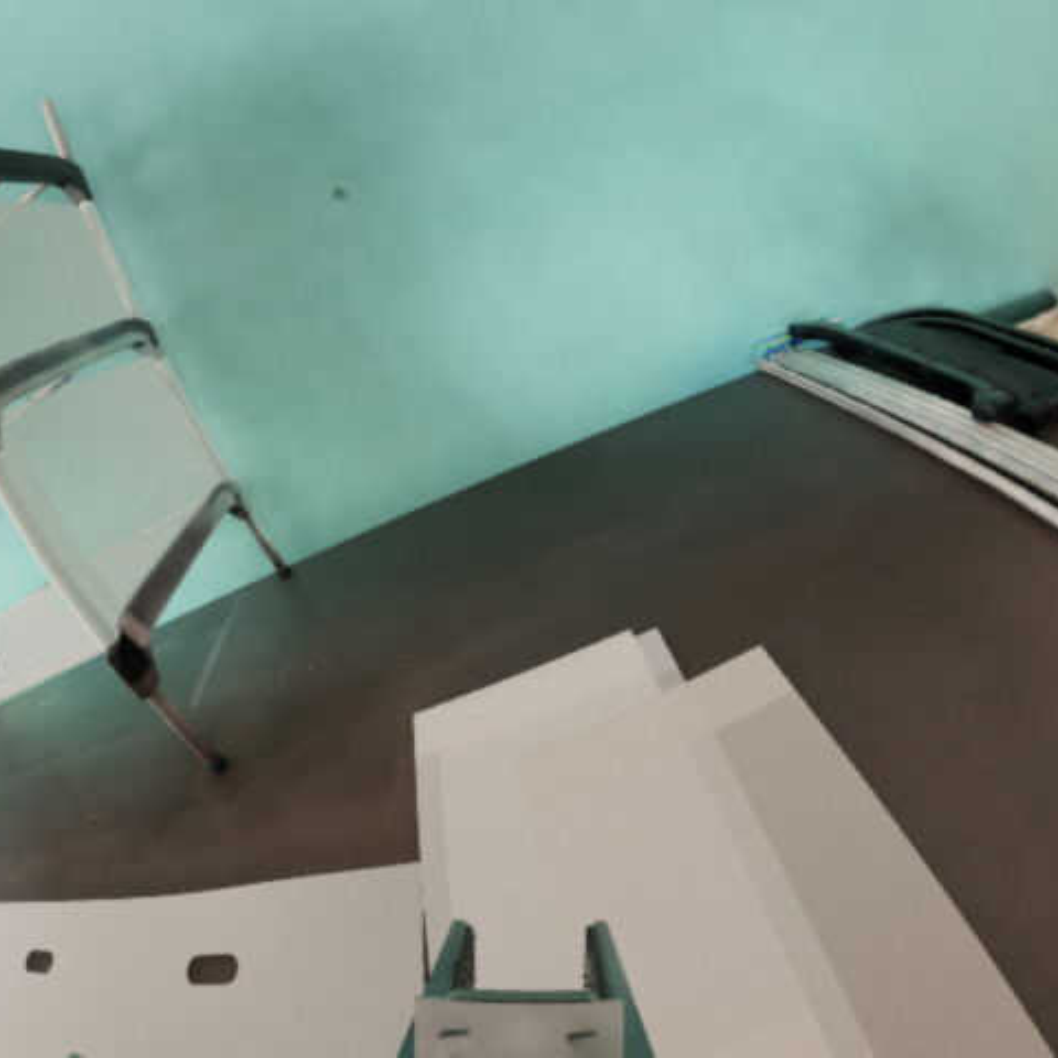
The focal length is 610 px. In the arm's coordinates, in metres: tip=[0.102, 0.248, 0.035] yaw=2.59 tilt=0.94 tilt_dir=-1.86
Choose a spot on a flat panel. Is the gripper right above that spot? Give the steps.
Flat panel: at (521, 915)
Where the gripper would land: (581, 994)
Error right in the picture ~ -0.025 m
Error up in the picture ~ 0.040 m
Picture right, in the arm's axes = (cos(yaw), sin(yaw)) = (cos(2.59), sin(2.59)) = (-0.852, 0.524)
Picture up, in the arm's axes = (-sin(yaw), cos(yaw)) = (-0.524, -0.852)
Move = error right * picture right + error up * picture up = -0.025 * (-0.852, 0.524) + 0.040 * (-0.524, -0.852) = (0.000, -0.047) m
Target = tip + move = (0.102, 0.248) + (0.000, -0.047) = (0.102, 0.201) m
Length of the move = sqrt(0.000**2 + (-0.047)**2) = 0.047 m
Lined up (within 0.02 m)? 0.047 >= 0.02, so no
